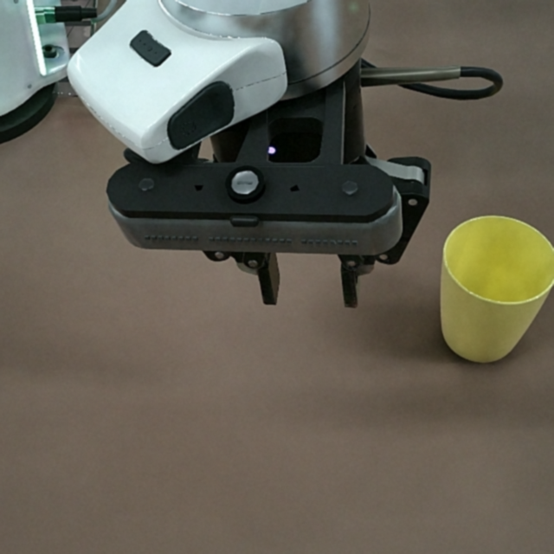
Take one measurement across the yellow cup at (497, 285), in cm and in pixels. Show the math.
True size ≈ 10.2 cm
Endpoints: (497, 216), (497, 359)
Size in pixels = 359 − 216 = 143 px
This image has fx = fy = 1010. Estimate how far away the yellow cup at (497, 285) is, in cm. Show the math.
Depth = focal length × true size ÷ size in pixels = 1010 × 10.2 ÷ 143 = 72.0 cm
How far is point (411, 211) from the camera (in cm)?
51.0
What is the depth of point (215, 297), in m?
0.76
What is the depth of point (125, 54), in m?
0.41
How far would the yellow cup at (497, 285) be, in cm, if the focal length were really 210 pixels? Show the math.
Depth = focal length × true size ÷ size in pixels = 210 × 10.2 ÷ 143 = 15.0 cm
